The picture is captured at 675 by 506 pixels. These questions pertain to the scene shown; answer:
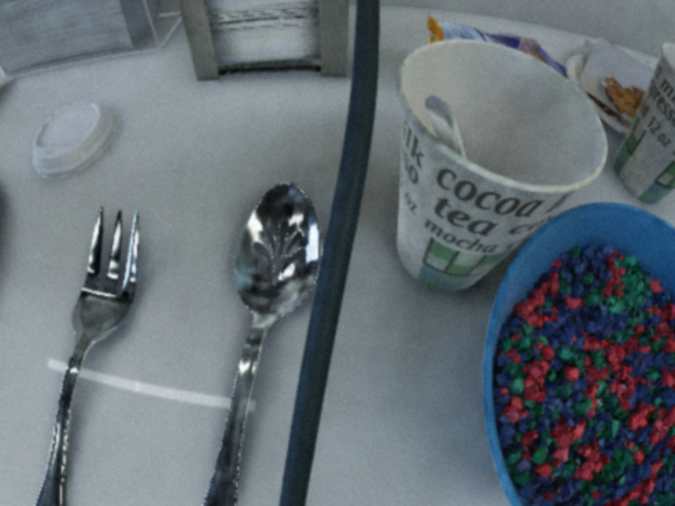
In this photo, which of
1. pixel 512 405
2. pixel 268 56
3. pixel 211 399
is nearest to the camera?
pixel 512 405

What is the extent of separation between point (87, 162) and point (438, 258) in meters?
0.274

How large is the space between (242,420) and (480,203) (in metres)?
0.143

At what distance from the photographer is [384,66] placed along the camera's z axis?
12.44 inches

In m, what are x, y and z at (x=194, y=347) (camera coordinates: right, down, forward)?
(-0.078, 0.053, 0.194)

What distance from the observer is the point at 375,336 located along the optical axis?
0.200 metres

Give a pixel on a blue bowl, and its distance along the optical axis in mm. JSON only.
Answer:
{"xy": [635, 228], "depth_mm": 166}

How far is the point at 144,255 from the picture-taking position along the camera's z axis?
0.721 feet

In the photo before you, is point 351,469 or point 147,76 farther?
point 147,76

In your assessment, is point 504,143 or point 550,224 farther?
point 504,143

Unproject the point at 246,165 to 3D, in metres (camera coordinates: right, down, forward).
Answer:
(-0.064, -0.061, 0.256)

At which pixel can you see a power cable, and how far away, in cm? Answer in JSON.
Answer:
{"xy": [317, 372], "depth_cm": 10.5}

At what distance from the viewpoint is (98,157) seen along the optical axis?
0.260 meters

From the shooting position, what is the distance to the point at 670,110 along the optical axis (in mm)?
177

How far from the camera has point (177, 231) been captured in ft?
0.752

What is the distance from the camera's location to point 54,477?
14.5 centimetres

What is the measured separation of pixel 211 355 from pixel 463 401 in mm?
135

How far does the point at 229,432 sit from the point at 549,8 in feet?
1.793

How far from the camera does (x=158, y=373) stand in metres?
0.185
